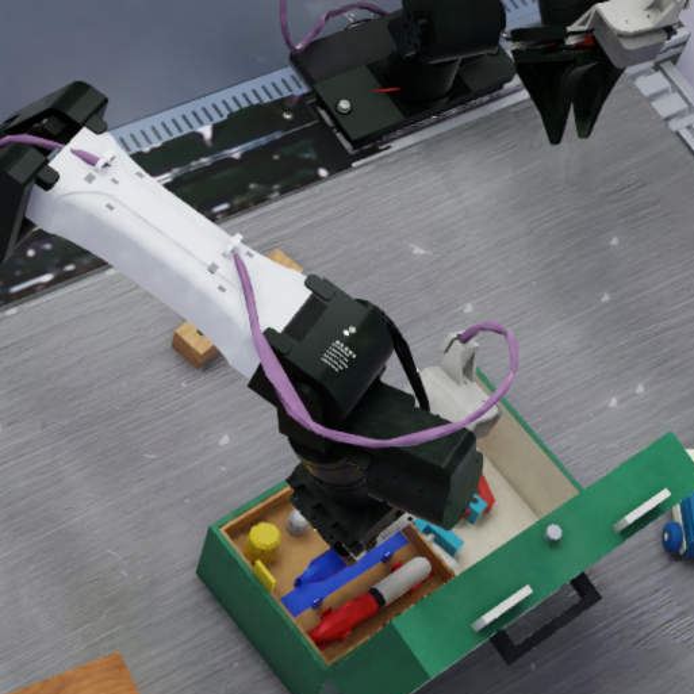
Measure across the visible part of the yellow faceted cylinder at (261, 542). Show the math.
Actual size ~ 2.6 cm
Edge pixels: (246, 539), (278, 547)
Size in the image = sqrt((278 - 246)**2 + (547 - 539)**2) = 33 px
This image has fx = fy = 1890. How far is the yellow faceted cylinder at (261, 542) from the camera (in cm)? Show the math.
Depth = focal length * actual size / size in the image = 1890 * 2.6 / 33 = 148.9 cm
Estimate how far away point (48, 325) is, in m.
1.616
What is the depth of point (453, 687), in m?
1.535
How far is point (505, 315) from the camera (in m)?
1.733
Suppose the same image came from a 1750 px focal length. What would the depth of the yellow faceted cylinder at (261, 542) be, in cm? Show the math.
Depth = focal length * actual size / size in the image = 1750 * 2.6 / 33 = 137.9 cm
